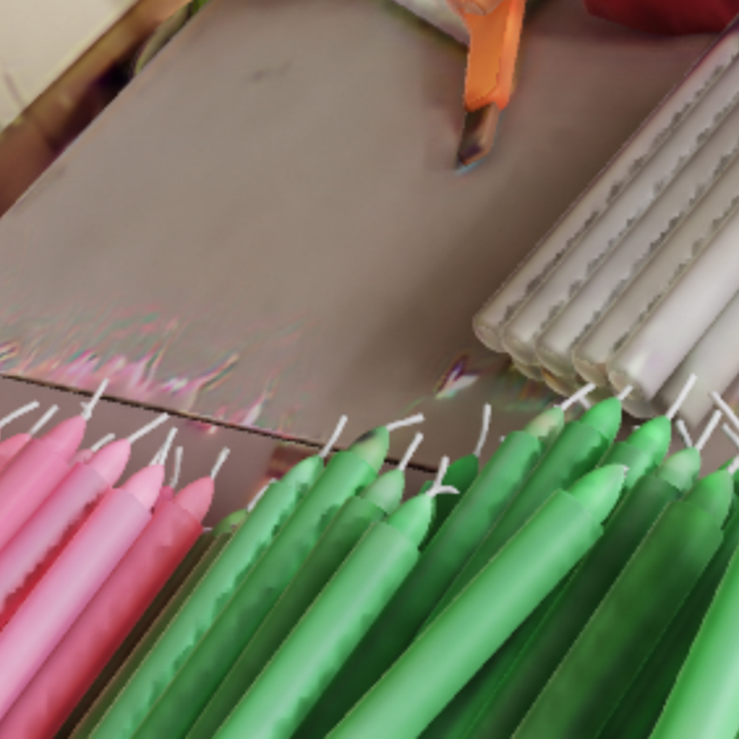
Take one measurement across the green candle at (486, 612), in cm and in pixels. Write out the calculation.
Real span: about 2.2 cm
Edge pixels: (462, 590), (510, 634)
Span in pixels = sqrt((510 - 462)^2 + (634 - 590)^2) = 65 px
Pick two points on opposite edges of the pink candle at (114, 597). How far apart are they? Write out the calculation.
Real span: about 2.2 cm
Edge pixels: (100, 587), (140, 617)
Span in pixels = sqrt((140 - 100)^2 + (617 - 587)^2) = 50 px
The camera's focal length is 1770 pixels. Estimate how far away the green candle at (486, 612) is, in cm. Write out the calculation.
Distance = focal length * real span / span in pixels = 1770 * 2.2 / 65 = 59.9 cm
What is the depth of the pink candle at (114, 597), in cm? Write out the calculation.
Distance = focal length * real span / span in pixels = 1770 * 2.2 / 50 = 77.9 cm
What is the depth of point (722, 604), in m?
0.544
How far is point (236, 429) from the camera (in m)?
0.918
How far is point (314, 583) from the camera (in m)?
0.704
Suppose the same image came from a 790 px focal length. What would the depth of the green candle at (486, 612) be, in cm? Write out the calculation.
Distance = focal length * real span / span in pixels = 790 * 2.2 / 65 = 26.7 cm
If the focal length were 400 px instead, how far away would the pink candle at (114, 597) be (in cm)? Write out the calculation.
Distance = focal length * real span / span in pixels = 400 * 2.2 / 50 = 17.6 cm
